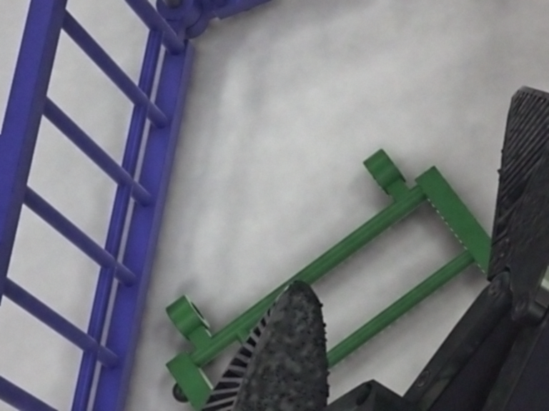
range to the panel located at 407,200 = 63.6 cm
depth gap the spot at pixel 392,315 vs the spot at pixel 468,313 = 20.0 cm
distance from the panel located at 407,200 to the spot at pixel 89,359 = 11.3 cm
the spot at pixel 89,359 camera range = 62.5 cm
measured depth of the spot at pixel 349,93 = 66.6 cm
distance from the spot at pixel 392,315 to the spot at pixel 468,313 = 20.0 cm
